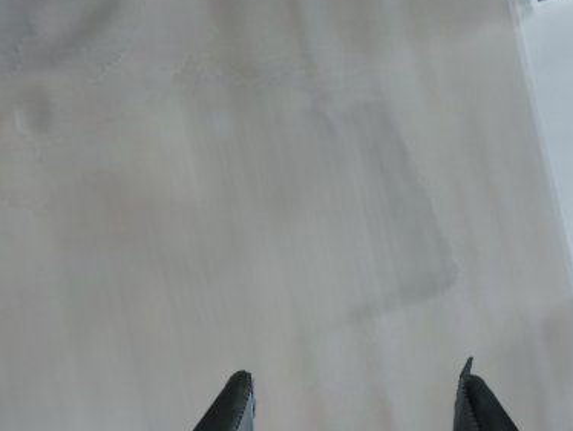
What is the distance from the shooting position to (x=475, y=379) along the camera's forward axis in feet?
0.301

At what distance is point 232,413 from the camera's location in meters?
0.088

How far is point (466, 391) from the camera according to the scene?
0.089 metres

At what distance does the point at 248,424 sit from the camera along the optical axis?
95 millimetres

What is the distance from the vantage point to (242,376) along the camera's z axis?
0.098 m

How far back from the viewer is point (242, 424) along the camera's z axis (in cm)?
8.9

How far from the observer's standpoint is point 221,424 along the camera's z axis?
0.085 metres

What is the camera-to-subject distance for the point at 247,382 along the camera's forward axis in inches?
3.81
